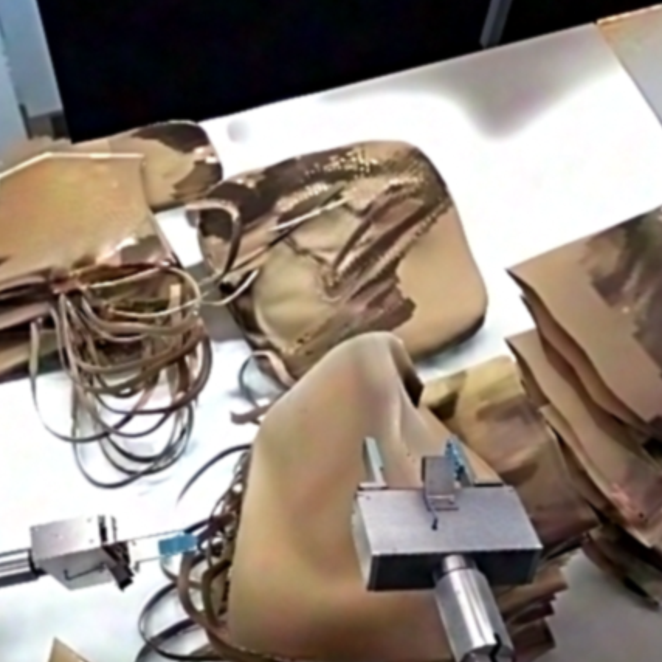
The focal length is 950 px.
The distance between the lens and the tote bag at 19,231 is 157 cm.
The distance between the lens and the surface at 568,109 is 188 cm.
The distance between the lens and the surface at 51,543 is 106 cm.
The distance between the lens and the surface at 268,248 is 156 cm.
The distance between the lens and the surface at 538,337 is 141 cm.
The distance between the lens and the surface at 165,242 is 159 cm.
